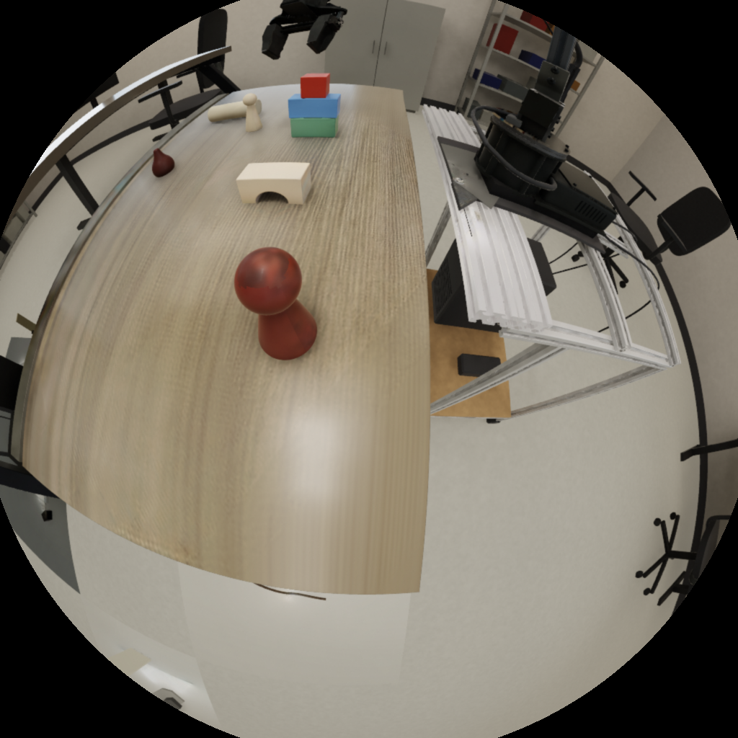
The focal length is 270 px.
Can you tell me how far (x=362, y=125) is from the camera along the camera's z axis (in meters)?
0.270

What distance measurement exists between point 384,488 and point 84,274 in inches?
14.33

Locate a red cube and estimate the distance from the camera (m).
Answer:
[321, 90], 0.182 m

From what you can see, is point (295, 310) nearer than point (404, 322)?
Yes

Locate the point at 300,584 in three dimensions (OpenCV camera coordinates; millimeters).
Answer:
(-41, 128, 121)

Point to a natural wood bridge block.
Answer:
(276, 180)

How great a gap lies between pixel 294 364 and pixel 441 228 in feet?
2.265

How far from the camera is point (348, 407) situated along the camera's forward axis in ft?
0.515

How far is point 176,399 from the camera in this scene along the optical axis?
0.475ft

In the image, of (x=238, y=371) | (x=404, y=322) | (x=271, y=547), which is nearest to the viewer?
(x=271, y=547)

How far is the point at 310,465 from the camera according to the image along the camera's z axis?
144 mm

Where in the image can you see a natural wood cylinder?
[236,107]

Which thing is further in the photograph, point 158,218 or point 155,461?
point 158,218

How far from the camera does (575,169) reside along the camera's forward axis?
218 millimetres

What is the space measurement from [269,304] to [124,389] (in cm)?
14.9

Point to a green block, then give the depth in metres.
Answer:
(329,130), 0.238 metres

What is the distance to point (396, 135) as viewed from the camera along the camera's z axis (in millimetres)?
268

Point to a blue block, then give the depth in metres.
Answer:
[309, 110], 0.208 metres

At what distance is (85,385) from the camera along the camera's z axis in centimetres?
13.4

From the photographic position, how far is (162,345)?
15.3 centimetres

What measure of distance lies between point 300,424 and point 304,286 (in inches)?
3.68

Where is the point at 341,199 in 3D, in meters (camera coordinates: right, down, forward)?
(-0.024, -0.153, 0.210)
